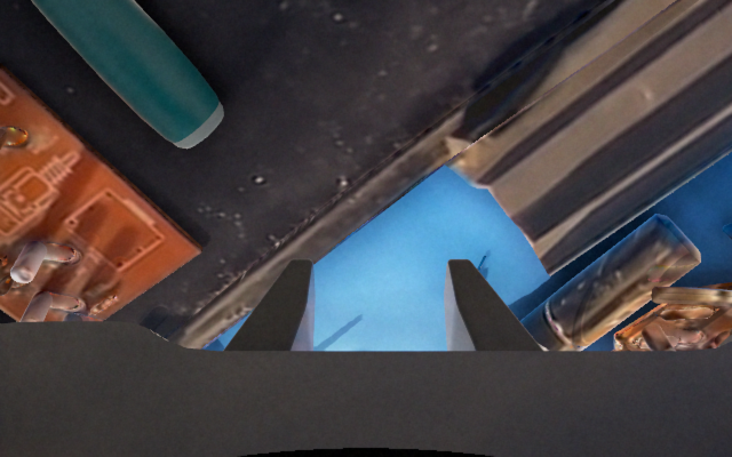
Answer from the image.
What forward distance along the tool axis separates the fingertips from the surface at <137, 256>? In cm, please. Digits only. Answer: 3.9
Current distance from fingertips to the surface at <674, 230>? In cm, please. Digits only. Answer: 9.3
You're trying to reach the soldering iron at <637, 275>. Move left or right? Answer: right
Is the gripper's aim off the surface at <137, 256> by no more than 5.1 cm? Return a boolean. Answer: false
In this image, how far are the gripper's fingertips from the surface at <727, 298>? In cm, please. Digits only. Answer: 10.5
